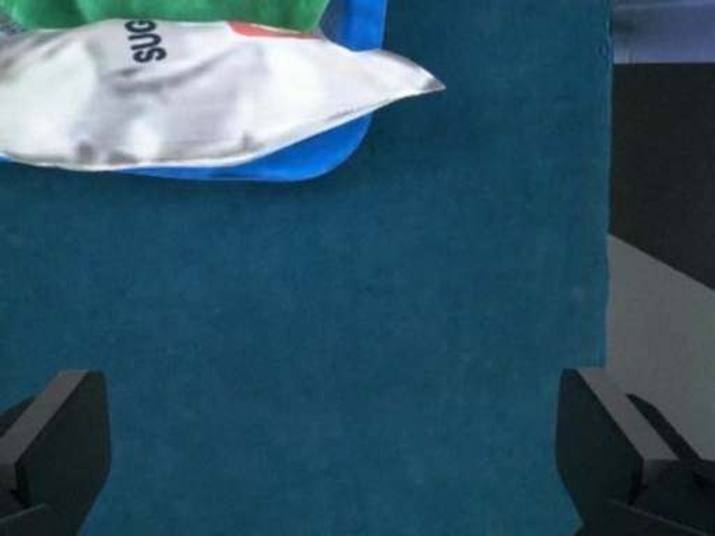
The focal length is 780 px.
Aligning the TCP with the white packet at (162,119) requires a shift to the left.
The sideways correction needed to align the end effector with point (52,78) is 10.7 cm left.
In the left-right direction, point (701,150) is displaced from the claw by 23.5 cm right.
Distance from the claw tips to point (83,36) is estimated at 22.6 cm.
In the wrist view, the vertical jog that puts the tool tip in line with the white packet is 4.4 cm up.
